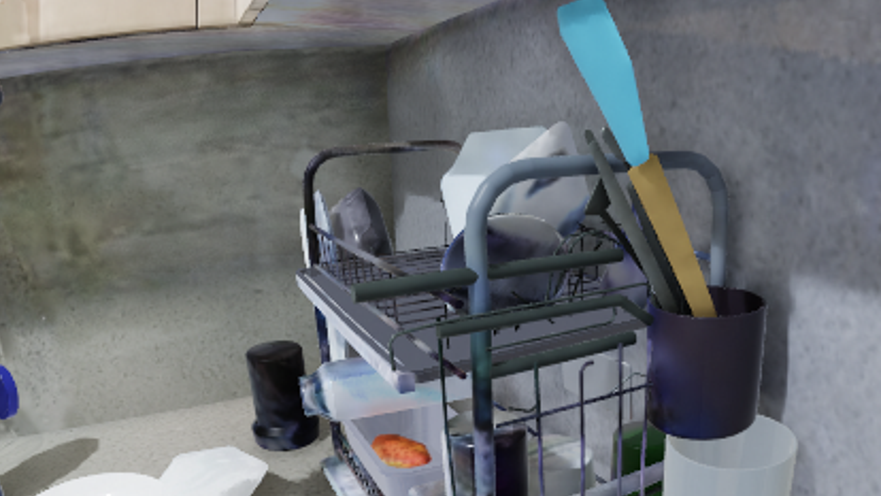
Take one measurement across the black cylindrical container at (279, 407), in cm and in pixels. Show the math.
Actual size ≈ 15.9 cm
Edges: (277, 340), (287, 451)
Apparent size = sqrt((287 - 277)^2 + (451 - 340)^2) = 111 px
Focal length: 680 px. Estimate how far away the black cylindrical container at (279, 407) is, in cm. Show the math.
Depth = focal length * actual size / apparent size = 680 * 15.9 / 111 = 97.4 cm
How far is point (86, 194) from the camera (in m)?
0.91
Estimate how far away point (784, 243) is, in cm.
45.0
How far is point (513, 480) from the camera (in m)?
0.47
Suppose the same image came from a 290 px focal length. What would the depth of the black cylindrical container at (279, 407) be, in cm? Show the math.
Depth = focal length * actual size / apparent size = 290 * 15.9 / 111 = 41.5 cm
